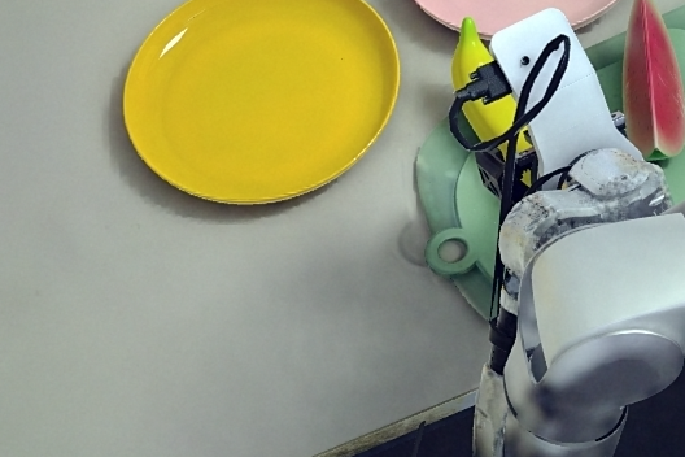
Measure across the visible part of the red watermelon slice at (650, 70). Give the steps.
Physical size ≈ 3.8 cm
Edges: (622, 74), (678, 68)
Size in pixels = √((678 − 622)² + (74 − 68)²) = 56 px
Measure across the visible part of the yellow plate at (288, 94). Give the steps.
Physical size ≈ 19.7 cm
Edges: (124, 88), (398, 88)
Size in pixels = 398 − 124 = 274 px
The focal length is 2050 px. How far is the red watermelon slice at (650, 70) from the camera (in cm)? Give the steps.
Depth = focal length × physical size / size in pixels = 2050 × 3.8 / 56 = 139.1 cm
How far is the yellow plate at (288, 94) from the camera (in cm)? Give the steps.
Depth = focal length × physical size / size in pixels = 2050 × 19.7 / 274 = 147.4 cm
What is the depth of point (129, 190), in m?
1.439
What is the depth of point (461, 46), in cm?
140.0
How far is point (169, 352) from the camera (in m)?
1.362
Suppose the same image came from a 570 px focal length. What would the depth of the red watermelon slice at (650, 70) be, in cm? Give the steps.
Depth = focal length × physical size / size in pixels = 570 × 3.8 / 56 = 38.7 cm
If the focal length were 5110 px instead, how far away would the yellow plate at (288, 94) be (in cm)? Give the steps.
Depth = focal length × physical size / size in pixels = 5110 × 19.7 / 274 = 367.4 cm
